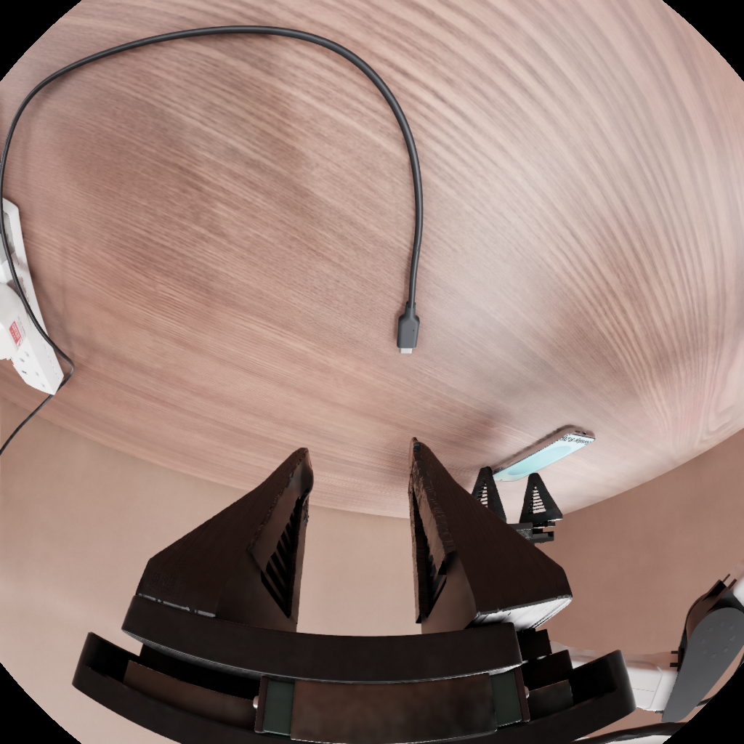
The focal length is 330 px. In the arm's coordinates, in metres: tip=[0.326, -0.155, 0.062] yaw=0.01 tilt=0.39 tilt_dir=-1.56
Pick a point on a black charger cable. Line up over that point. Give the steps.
Black charger cable: pixel (338, 50)
Where the gripper would land: (365, 300)
Offset right in the picture ≈ -0.008 m
Offset up in the picture ≈ 0.123 m
Picture right, in the arm's axes = (cos(yaw), sin(yaw)) = (cos(0.01), sin(0.01)) = (1.000, 0.010)
Picture up, in the arm's axes = (-sin(yaw), cos(yaw)) = (-0.010, 1.000)
Move = offset right × picture right + offset up × picture up = -0.008 × (1.000, 0.010) + 0.123 × (-0.010, 1.000) = (-0.009, 0.123) m
Target = tip + move = (0.326, -0.155) + (-0.009, 0.123) = (0.317, -0.032) m
Distance to move = √((-0.009)² + 0.123²) = 0.123 m
Lined up to begin with (within 0.02 m)? 0.123 ≥ 0.02, so no
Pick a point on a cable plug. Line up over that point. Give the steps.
Cable plug: pixel (405, 330)
Where the gripper would land: (365, 300)
Offset right in the picture ≈ 0.022 m
Offset up in the picture ≈ -0.018 m
Picture right, in the arm's axes = (cos(yaw), sin(yaw)) = (cos(0.01), sin(0.01)) = (1.000, 0.010)
Picture up, in the arm's axes = (-sin(yaw), cos(yaw)) = (-0.010, 1.000)
Move = offset right × picture right + offset up × picture up = 0.022 × (1.000, 0.010) + (-0.018) × (-0.010, 1.000) = (0.022, -0.018) m
Target = tip + move = (0.326, -0.155) + (0.022, -0.018) = (0.348, -0.173) m
Distance to move = √(0.022² + (-0.018)²) = 0.028 m
Lined up to begin with (within 0.02 m)? 0.028 ≥ 0.02, so no
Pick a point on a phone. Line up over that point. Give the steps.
Phone: pixel (548, 454)
Where the gripper would land: (365, 300)
Offset right in the picture ≈ 0.214 m
Offset up in the picture ≈ -0.215 m
Picture right, in the arm's axes = (cos(yaw), sin(yaw)) = (cos(0.01), sin(0.01)) = (1.000, 0.010)
Picture up, in the arm's axes = (-sin(yaw), cos(yaw)) = (-0.010, 1.000)
Move = offset right × picture right + offset up × picture up = 0.214 × (1.000, 0.010) + (-0.215) × (-0.010, 1.000) = (0.216, -0.213) m
Target = tip + move = (0.326, -0.155) + (0.216, -0.213) = (0.542, -0.368) m
Distance to move = √(0.216² + (-0.213)²) = 0.303 m
Lined up to begin with (within 0.02 m)? 0.303 ≥ 0.02, so no
